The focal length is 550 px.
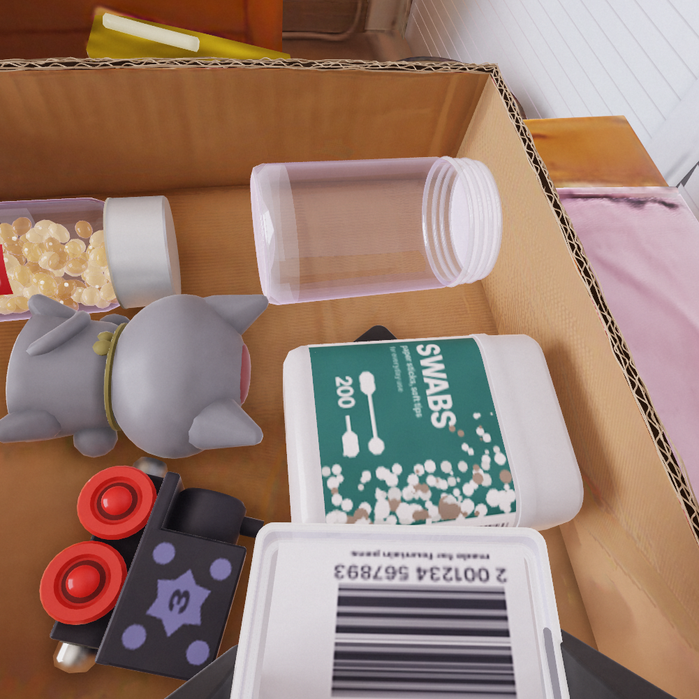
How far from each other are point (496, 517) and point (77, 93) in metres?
0.202

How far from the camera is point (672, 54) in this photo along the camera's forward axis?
529 mm

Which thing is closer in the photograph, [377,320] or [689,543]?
[689,543]

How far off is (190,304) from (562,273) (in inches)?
4.90

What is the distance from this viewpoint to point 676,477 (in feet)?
0.472

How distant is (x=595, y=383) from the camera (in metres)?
0.172

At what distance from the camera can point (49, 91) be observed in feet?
0.650

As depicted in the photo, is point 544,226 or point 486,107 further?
point 486,107

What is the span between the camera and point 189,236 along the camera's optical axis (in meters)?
0.237

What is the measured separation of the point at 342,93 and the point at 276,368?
11.4cm

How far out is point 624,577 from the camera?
0.166m

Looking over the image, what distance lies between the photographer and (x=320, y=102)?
22.1 cm

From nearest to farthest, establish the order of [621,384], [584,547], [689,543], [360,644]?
1. [360,644]
2. [689,543]
3. [621,384]
4. [584,547]

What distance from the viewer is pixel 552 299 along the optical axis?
0.192 meters

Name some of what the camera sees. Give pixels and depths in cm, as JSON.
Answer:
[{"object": "black toy train car", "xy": [173, 603], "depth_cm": 15.2}, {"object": "clear plastic jar", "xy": [378, 223], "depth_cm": 19.2}, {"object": "gray cat figurine", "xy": [102, 369], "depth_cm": 17.3}]

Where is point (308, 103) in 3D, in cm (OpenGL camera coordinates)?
(-1.6, 10.0, -22.1)

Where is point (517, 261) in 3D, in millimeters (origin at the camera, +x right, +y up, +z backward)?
(67, 35, -214)

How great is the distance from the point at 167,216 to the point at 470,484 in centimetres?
14.1
